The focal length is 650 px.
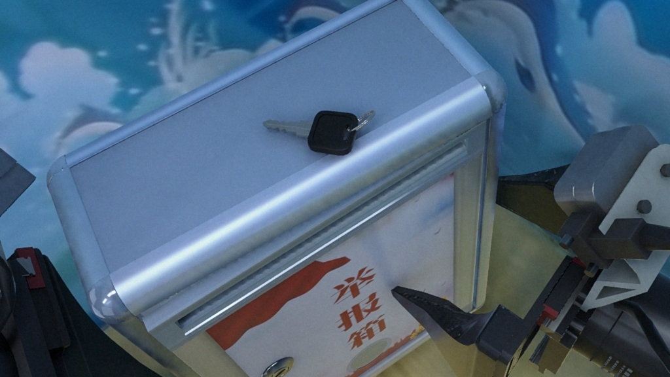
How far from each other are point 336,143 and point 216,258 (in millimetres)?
73

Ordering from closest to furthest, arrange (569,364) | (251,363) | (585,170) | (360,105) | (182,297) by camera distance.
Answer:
(585,170) → (182,297) → (360,105) → (251,363) → (569,364)

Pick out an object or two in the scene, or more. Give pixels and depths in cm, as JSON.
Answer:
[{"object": "small key", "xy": [332, 127], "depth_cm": 29.7}]

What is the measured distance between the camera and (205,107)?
321 mm

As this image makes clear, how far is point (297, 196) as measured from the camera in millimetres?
289

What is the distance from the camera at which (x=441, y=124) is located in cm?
30.0

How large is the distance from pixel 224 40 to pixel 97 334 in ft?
0.787

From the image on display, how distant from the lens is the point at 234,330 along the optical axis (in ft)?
1.083

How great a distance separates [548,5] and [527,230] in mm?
266

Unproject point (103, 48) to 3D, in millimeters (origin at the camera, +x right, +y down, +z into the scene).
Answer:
(-157, -95, 443)

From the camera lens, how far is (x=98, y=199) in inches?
11.87

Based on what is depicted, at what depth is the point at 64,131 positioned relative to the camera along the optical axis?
1.547 feet

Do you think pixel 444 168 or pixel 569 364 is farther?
pixel 569 364

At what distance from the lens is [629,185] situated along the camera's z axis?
257mm

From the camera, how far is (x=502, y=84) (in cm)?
30.8

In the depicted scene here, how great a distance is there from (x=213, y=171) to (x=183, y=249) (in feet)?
0.132

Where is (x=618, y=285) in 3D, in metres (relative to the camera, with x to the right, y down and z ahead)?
(0.117, 0.040, 0.269)

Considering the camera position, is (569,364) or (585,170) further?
(569,364)
